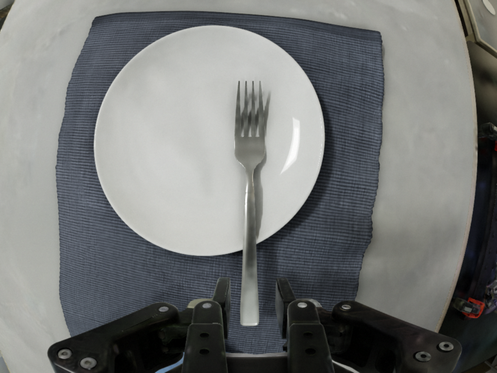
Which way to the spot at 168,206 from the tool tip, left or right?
Hmm, left.
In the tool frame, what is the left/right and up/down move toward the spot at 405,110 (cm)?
In the tool frame, pointing the fingers straight at the spot at 405,110 calls for a shift of 16.2 centimetres to the right and 14.6 centimetres up.
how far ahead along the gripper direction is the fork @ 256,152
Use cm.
Approximately 5.6 centimetres.
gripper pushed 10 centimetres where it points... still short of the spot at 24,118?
No.
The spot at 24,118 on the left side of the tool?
Yes.
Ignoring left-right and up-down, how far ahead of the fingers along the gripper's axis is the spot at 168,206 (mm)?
Roughly 59 millimetres.
